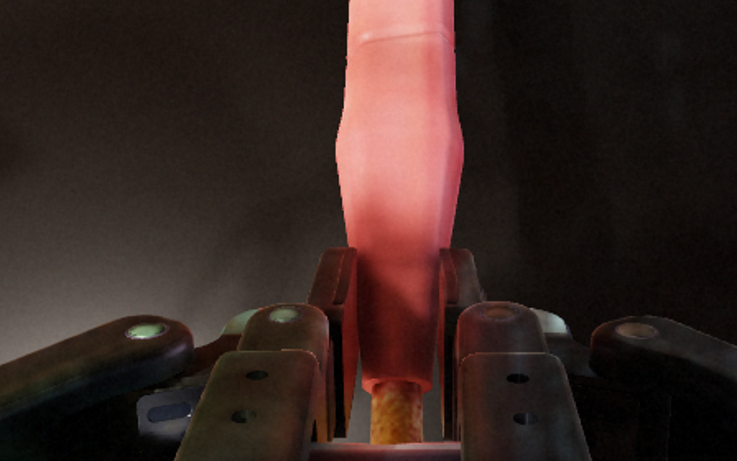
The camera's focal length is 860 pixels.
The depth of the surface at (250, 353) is 10.0 cm.
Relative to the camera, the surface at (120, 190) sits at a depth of 30.3 cm.
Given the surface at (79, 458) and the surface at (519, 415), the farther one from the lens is the surface at (79, 458).
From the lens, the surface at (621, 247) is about 28.3 cm away.
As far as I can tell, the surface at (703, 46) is 29.7 cm from the camera.
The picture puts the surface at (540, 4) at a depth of 30.7 cm.
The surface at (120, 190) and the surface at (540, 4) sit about 16.2 cm from each other.
